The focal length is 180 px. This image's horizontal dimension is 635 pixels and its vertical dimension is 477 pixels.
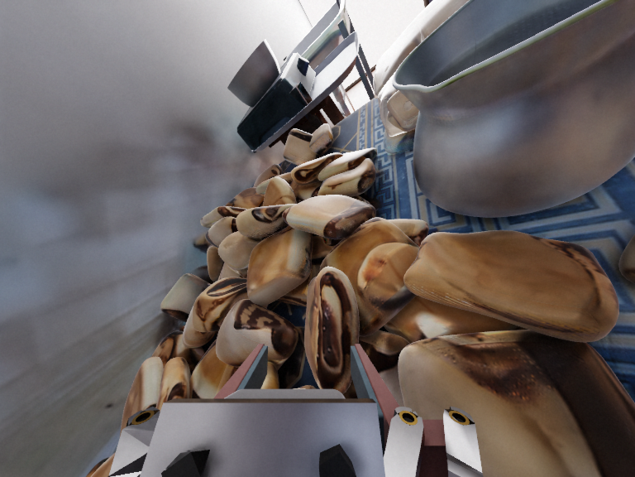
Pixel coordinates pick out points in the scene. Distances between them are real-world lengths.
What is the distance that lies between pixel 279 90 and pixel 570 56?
66.5 centimetres

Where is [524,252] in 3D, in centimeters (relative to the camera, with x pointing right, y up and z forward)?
(16.6, -1.2, 14.7)

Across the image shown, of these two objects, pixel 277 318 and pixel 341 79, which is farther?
pixel 341 79

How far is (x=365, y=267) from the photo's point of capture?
0.206 m

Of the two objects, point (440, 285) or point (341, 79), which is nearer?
point (440, 285)

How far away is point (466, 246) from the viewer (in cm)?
16.7

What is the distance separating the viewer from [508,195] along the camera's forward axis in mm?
162

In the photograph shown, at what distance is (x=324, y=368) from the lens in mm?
151

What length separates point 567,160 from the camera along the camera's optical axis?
0.442 ft

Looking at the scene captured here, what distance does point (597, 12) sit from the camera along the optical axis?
84mm

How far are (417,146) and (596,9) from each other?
12.6 cm

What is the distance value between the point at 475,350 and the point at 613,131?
0.176 m

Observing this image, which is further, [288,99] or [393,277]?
[288,99]

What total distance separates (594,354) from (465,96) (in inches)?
7.28

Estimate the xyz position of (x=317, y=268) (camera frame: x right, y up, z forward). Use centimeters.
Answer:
(-0.1, -4.8, 28.9)

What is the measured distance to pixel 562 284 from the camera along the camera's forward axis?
4.62 inches

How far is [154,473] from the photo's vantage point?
20 mm
